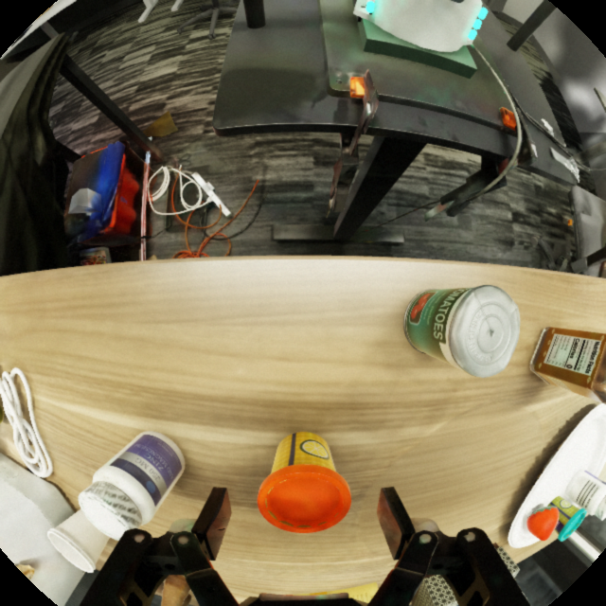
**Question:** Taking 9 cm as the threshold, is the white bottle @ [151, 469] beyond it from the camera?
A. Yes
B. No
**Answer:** A.

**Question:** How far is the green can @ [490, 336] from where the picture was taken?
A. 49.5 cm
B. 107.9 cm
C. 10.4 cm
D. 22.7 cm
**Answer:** C.

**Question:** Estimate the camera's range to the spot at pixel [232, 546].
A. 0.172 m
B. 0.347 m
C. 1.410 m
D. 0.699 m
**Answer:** A.

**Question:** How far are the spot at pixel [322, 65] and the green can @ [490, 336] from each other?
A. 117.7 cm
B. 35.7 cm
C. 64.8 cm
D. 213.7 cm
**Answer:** B.

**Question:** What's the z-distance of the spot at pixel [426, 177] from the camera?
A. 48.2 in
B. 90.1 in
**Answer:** A.

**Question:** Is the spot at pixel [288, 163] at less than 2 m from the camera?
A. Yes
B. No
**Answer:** A.

